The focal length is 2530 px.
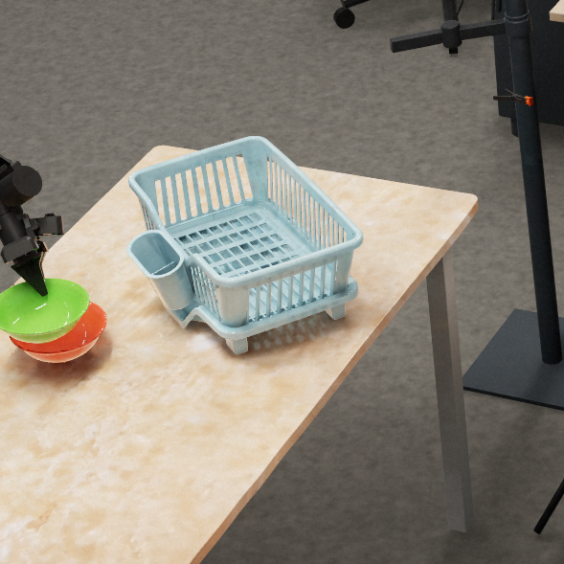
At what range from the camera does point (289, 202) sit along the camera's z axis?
456.9cm

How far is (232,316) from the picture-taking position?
430.3 cm

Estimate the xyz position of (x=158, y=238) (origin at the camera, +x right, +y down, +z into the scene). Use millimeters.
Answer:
(-217, -76, 4448)

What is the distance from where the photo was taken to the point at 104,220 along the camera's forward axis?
4806 mm

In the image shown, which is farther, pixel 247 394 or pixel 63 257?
pixel 63 257

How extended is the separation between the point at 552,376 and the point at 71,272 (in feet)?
4.264

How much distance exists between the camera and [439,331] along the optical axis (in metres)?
4.836

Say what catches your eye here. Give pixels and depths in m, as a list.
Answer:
- blue dishrack (276,266): 4.236 m
- blue cutlery cup (158,252): 4.466 m
- green bowl (27,322): 4.362 m

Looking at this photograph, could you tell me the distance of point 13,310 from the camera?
14.341 feet

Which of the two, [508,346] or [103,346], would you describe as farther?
[508,346]

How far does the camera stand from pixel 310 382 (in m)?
4.276

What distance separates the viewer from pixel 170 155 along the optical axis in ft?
16.385

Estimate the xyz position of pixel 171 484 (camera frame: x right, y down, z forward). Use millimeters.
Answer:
(-177, 325, 4078)

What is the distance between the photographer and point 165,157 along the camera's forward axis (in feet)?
16.371

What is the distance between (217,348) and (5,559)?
2.064 feet

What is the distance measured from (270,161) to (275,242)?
0.502 feet

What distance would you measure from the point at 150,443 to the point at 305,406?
0.872ft

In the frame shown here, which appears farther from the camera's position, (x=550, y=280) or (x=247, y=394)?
(x=550, y=280)
